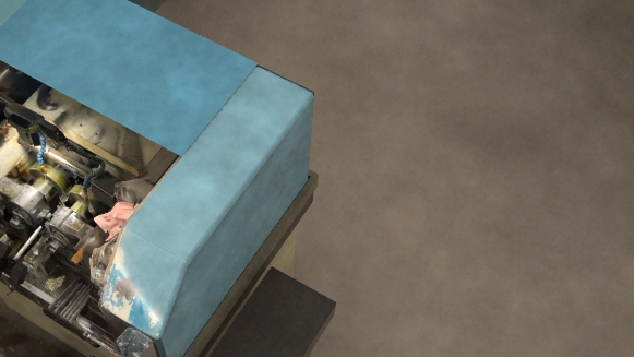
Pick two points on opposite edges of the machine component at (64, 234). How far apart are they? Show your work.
Physical size ~ 15.4 cm
Edges: (53, 248), (83, 213)
Size in the image = sqrt((83 - 53)**2 + (248 - 213)**2) = 46 px
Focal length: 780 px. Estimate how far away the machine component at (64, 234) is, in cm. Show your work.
Depth = focal length * physical size / size in the image = 780 * 15.4 / 46 = 261.1 cm
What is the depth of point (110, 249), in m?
2.309
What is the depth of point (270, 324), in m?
2.834
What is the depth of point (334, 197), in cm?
395.0
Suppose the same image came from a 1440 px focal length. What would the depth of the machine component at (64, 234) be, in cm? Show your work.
Depth = focal length * physical size / size in the image = 1440 * 15.4 / 46 = 482.1 cm
